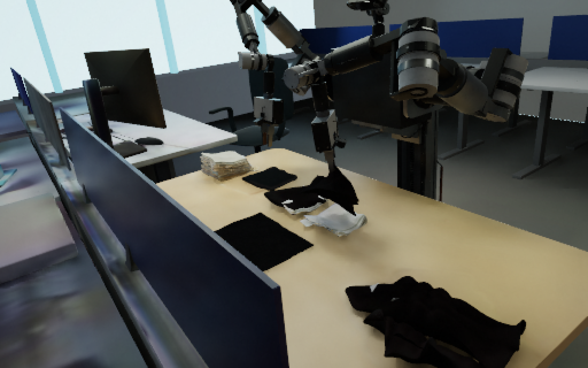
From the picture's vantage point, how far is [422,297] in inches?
32.90

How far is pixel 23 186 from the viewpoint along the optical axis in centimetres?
197.3

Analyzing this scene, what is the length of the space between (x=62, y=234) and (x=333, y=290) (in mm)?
821

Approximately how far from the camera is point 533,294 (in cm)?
92.7

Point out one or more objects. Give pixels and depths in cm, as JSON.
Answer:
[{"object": "monitor", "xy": [124, 100], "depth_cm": 209.9}, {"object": "crumpled black towel", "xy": [332, 188], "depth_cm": 116.6}, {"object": "folded black towel", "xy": [265, 182], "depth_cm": 168.1}]

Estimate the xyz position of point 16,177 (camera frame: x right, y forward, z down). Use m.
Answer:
(-1.412, 2.117, -0.032)

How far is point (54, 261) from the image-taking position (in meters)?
1.162

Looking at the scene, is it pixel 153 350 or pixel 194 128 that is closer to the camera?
pixel 153 350

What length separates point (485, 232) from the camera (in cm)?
118.5

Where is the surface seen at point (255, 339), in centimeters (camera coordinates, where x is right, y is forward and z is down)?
(-4.4, 47.8, 17.9)

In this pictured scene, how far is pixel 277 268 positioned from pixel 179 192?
0.739m

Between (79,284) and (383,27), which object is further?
(383,27)

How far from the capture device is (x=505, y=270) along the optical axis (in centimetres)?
101.6

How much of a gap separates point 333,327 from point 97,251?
0.725 m

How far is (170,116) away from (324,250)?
6.677 ft

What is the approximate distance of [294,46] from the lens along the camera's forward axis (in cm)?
174.3

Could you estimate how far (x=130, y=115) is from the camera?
6.987ft

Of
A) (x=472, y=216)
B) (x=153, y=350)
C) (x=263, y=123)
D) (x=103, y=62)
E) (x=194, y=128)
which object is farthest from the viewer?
(x=194, y=128)
